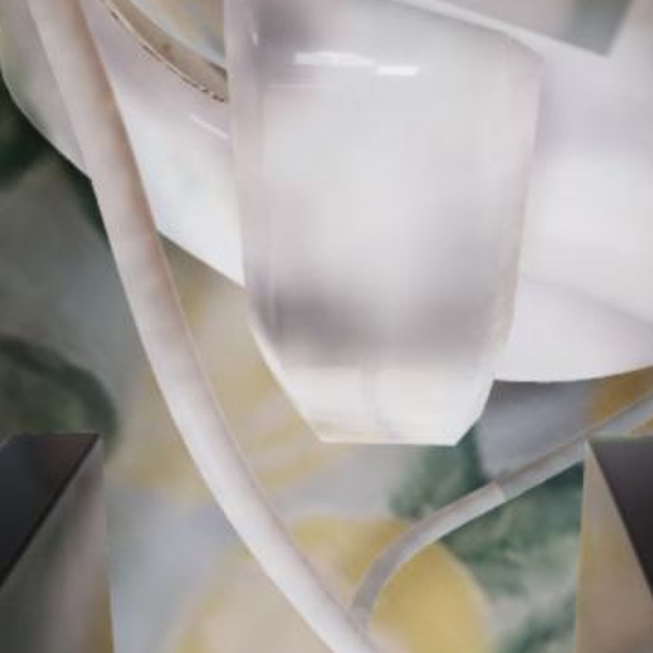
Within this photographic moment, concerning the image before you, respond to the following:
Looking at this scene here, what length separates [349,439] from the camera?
159 millimetres

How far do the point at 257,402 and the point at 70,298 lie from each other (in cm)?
5.0

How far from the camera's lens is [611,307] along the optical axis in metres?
0.24

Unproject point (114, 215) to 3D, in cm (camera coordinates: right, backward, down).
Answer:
(-2.1, -11.9, -1.1)

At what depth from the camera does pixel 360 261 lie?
103mm

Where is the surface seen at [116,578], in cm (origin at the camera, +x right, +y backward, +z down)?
(-4.6, -27.2, 5.5)

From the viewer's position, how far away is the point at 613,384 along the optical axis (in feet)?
0.89

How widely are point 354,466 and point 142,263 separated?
0.521ft

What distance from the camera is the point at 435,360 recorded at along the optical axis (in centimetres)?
11.1

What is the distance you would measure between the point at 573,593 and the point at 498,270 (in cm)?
17.8

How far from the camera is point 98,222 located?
0.28 metres

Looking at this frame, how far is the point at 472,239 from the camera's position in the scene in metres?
0.10

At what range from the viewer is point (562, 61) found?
0.09 metres

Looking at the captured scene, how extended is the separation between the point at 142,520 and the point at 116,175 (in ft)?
0.55

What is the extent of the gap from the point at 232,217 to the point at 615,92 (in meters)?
0.15

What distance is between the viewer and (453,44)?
8.8cm

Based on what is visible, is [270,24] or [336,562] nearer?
[270,24]

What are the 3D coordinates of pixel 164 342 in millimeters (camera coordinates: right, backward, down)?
(-16, -121, 1)

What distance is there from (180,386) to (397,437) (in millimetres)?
41
